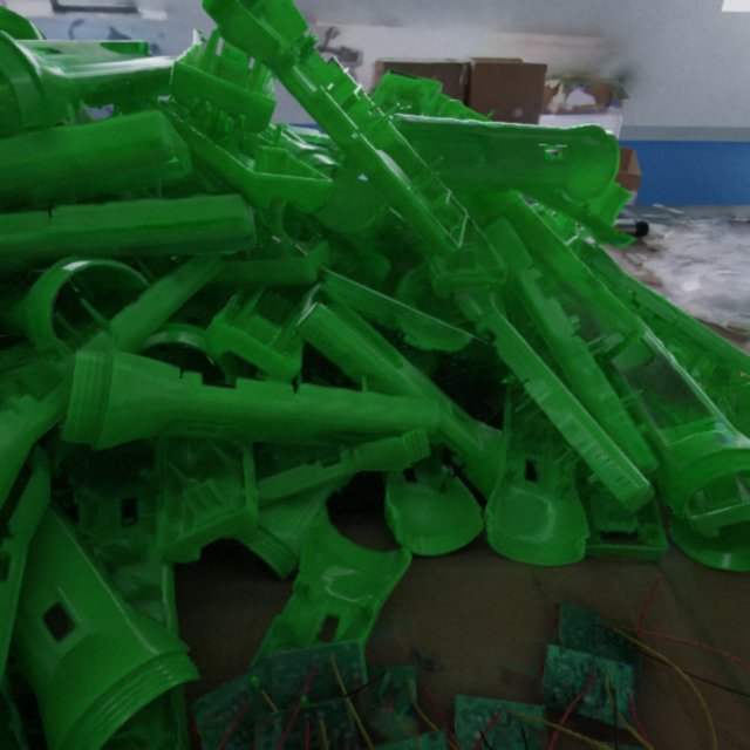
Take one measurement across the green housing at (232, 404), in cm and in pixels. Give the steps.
True size ≈ 15.9 cm
Opposite edges: (70, 399), (438, 411)
Apparent size = √((438 - 70)² + (411 - 399)²) = 368 px
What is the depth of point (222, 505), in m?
0.243
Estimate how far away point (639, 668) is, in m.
0.243
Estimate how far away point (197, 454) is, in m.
0.295
